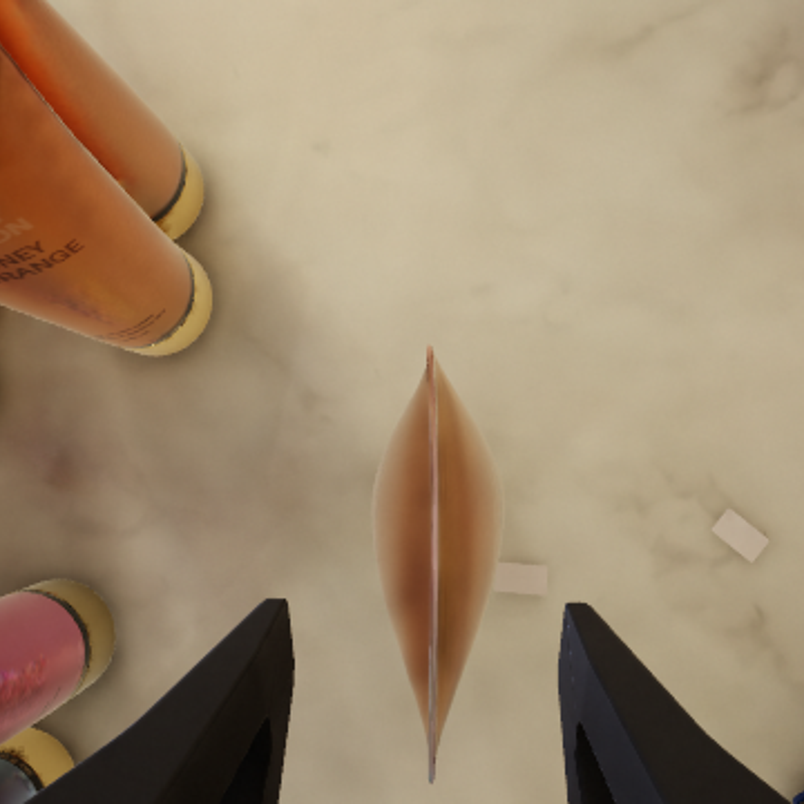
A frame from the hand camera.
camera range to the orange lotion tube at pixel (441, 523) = 14 cm
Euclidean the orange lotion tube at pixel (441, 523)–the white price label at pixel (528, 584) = 20 cm
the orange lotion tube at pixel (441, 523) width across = 3 cm
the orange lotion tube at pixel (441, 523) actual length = 7 cm
